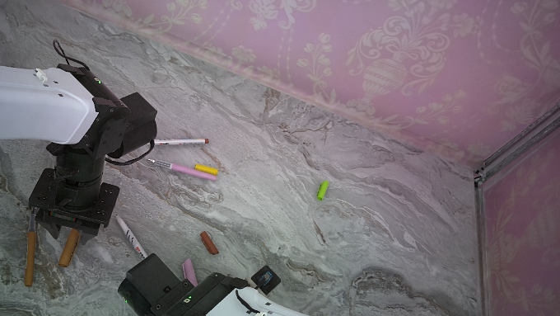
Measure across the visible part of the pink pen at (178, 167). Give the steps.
Real size ≈ 12.4 cm
Endpoints: (146, 159), (216, 178)
Size in the image = √((216 − 146)² + (178 − 159)²) = 73 px
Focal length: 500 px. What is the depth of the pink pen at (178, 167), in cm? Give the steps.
Distance from the camera = focal length × real size / size in the image = 500 × 12.4 / 73 = 84.9 cm
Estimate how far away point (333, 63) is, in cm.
100.4
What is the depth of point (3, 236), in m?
0.720
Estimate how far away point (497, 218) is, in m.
1.050
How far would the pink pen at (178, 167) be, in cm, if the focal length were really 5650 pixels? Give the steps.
Distance from the camera = focal length × real size / size in the image = 5650 × 12.4 / 73 = 959.7 cm
